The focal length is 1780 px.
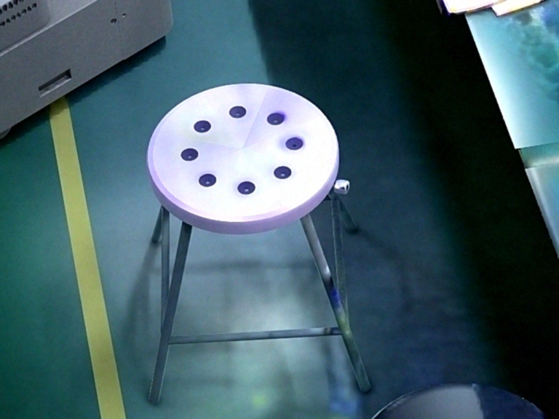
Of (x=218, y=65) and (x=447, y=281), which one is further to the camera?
(x=218, y=65)

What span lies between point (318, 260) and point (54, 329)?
1.861ft

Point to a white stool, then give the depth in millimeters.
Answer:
(243,154), 2876 millimeters

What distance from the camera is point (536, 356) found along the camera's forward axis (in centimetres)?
311.2

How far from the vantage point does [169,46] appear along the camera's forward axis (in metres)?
3.676

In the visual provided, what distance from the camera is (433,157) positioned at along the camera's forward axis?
3.436 metres

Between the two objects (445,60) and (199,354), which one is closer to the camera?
(199,354)

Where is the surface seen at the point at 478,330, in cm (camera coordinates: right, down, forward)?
(35.3, 21.5, 315.4)

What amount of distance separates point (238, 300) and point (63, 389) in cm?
35.7

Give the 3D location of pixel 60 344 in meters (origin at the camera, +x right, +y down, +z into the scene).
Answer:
(-0.391, 0.241, 3.177)

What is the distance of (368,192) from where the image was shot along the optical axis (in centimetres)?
338.4

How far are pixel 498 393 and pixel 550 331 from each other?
63.9 centimetres

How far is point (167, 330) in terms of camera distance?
2985mm

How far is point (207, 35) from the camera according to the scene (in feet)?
12.119

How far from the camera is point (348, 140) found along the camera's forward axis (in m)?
3.477

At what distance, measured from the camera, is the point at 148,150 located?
2895 millimetres

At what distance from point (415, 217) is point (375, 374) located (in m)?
0.373

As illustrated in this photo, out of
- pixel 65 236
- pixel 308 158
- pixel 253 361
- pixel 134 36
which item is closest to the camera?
pixel 308 158
